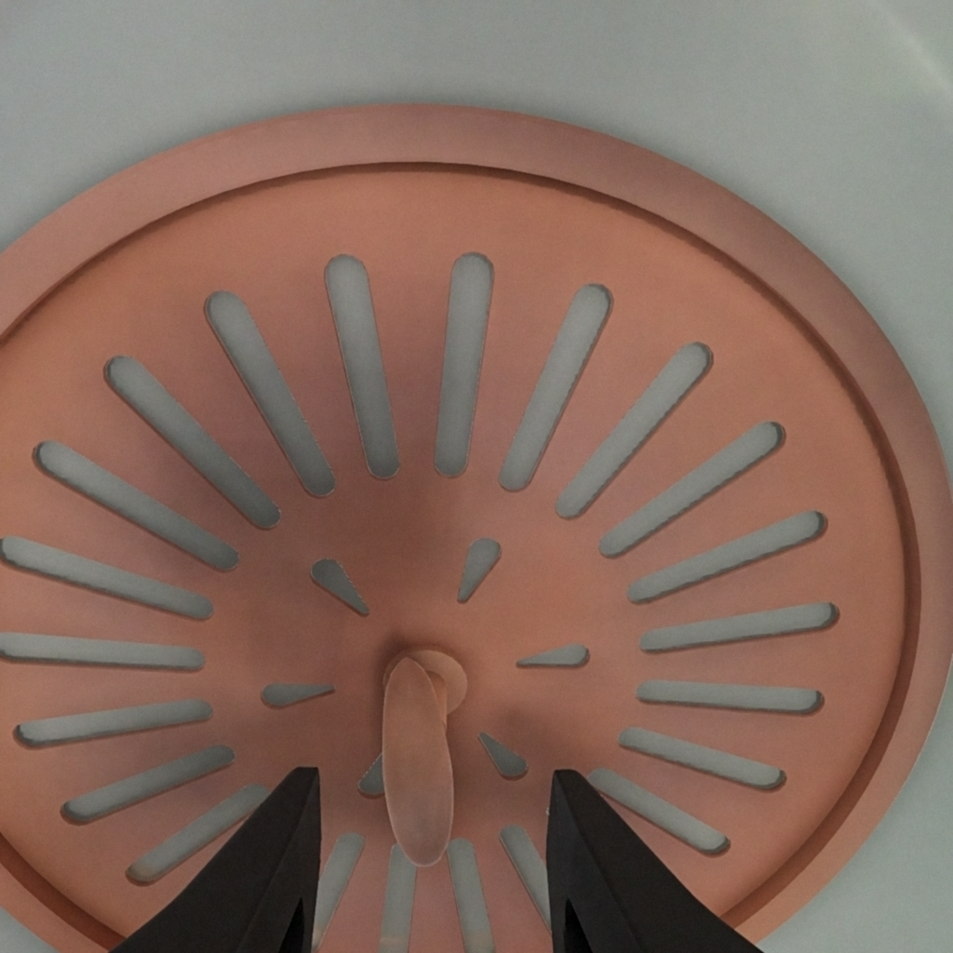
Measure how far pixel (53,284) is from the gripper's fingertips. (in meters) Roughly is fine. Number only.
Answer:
0.08
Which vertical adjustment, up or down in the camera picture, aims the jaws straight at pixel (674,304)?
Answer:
up
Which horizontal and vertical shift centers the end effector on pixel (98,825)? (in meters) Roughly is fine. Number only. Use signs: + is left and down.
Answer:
[0.06, 0.03]
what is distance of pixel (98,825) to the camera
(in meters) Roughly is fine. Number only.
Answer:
0.14
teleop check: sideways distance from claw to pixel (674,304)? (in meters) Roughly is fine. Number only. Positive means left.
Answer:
-0.03
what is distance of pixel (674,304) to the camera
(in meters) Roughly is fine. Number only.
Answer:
0.11
